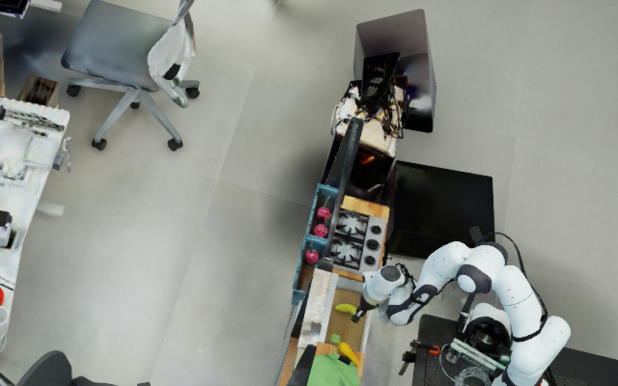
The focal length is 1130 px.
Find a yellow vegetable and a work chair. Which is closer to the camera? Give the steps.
Yellow vegetable: at (351, 355), depth ~ 422.1 cm
Work chair: at (141, 49), depth ~ 519.7 cm
Comparison: 422.1 < 519.7
Closer to the camera: yellow vegetable
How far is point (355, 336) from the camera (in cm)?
440.4
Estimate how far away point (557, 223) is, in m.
5.60
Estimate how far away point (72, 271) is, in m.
4.93
